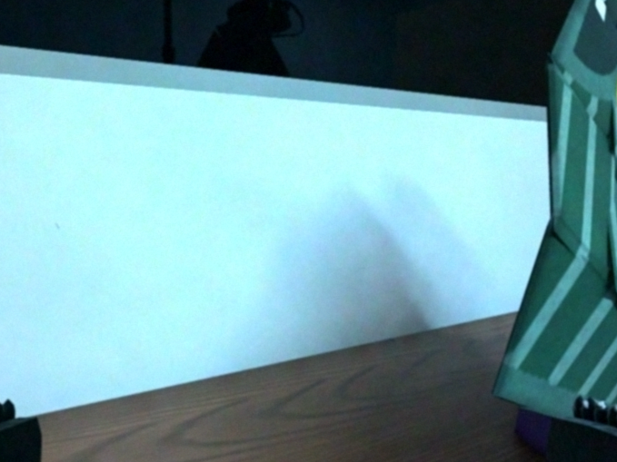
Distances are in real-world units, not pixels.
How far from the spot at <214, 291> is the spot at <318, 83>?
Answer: 300 mm
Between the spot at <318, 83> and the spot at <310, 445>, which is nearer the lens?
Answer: the spot at <310, 445>
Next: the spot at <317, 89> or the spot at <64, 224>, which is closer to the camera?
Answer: the spot at <64, 224>
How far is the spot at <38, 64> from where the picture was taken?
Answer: 455 mm
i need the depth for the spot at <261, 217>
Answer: 585 mm
